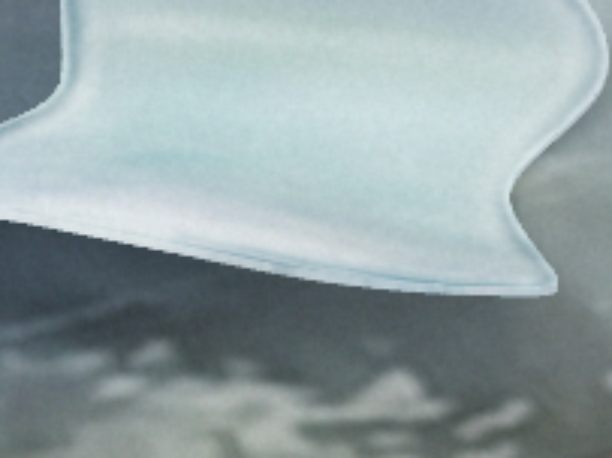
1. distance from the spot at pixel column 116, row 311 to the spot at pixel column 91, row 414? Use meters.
~0.013 meters
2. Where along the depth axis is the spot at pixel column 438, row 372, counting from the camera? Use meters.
~0.138 meters
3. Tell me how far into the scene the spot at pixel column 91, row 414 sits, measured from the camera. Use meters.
~0.131 meters
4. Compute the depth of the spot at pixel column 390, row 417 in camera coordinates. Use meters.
~0.133 meters
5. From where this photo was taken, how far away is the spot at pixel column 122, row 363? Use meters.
~0.136 meters
